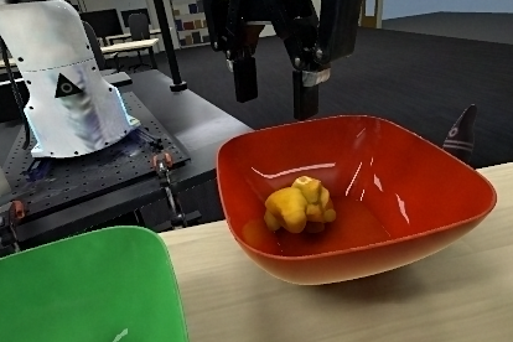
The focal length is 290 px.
How do the ochre plush bear at (291, 212) and the red bowl at (368, 156) compare, which is closer to the camera? -> the ochre plush bear
Could a parallel gripper set to 20cm close around the ochre plush bear at (291, 212)? -> yes
